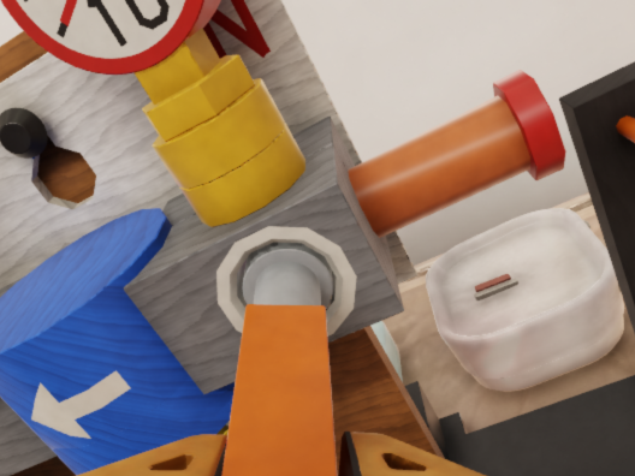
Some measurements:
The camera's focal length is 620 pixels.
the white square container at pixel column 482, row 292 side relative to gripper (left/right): right
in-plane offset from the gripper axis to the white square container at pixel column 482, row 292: 9.5 cm to the right, 8.3 cm down
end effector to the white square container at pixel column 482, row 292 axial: 19.7 cm
